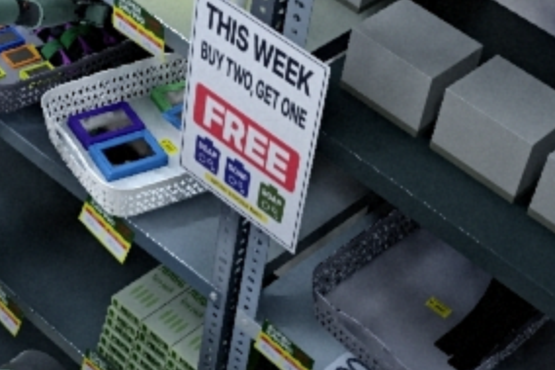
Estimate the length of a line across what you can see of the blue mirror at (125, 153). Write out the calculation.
Actual size ~ 10.5 cm
Opposite edges: (97, 162), (160, 143)
Size in pixels = sqrt((160 - 97)**2 + (162 - 143)**2) = 66 px
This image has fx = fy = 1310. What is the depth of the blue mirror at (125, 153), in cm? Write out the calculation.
Depth = focal length * actual size / size in pixels = 1310 * 10.5 / 66 = 208.4 cm
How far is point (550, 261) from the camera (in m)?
1.418
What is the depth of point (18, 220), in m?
2.422
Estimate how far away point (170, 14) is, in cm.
165.4
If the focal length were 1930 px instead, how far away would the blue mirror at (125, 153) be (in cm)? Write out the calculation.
Depth = focal length * actual size / size in pixels = 1930 * 10.5 / 66 = 307.0 cm
